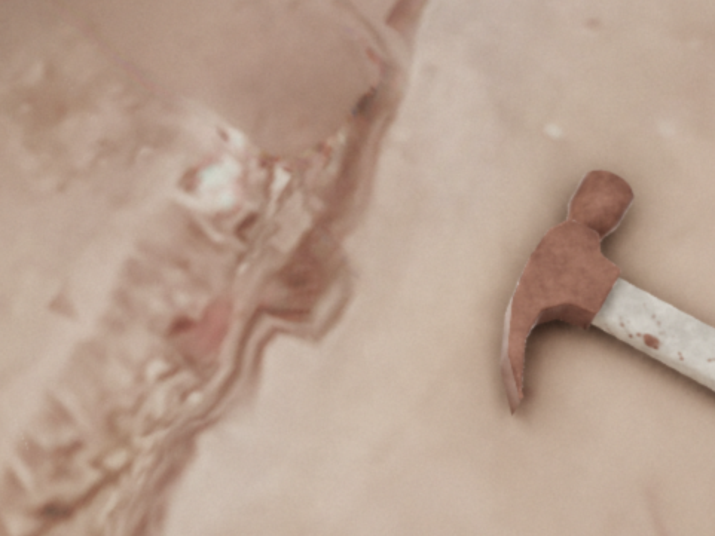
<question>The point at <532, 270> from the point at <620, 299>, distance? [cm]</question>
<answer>4.1cm</answer>
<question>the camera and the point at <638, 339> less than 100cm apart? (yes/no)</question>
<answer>Yes</answer>
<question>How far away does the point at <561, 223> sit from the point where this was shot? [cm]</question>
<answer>57.4cm</answer>
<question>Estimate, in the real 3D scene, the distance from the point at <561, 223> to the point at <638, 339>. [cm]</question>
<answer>6.3cm</answer>
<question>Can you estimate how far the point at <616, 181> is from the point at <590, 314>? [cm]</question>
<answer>6.7cm</answer>
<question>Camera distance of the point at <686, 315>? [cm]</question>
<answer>56.4cm</answer>
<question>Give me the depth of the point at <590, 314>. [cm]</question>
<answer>55.9cm</answer>
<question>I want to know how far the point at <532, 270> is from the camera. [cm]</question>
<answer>56.4cm</answer>
